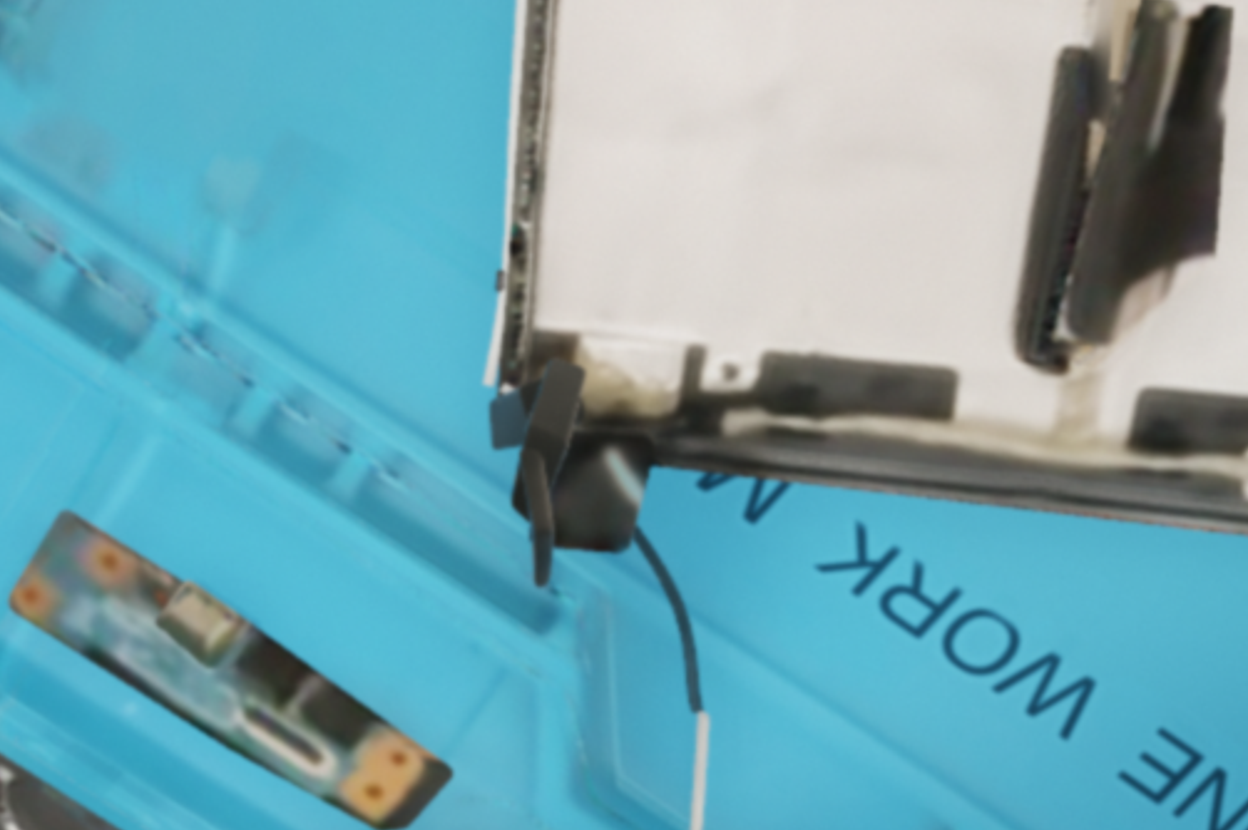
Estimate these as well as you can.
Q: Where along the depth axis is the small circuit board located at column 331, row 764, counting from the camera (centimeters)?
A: Somewhere near 19.1 cm.
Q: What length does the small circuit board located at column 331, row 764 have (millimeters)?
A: It's about 80 mm long.
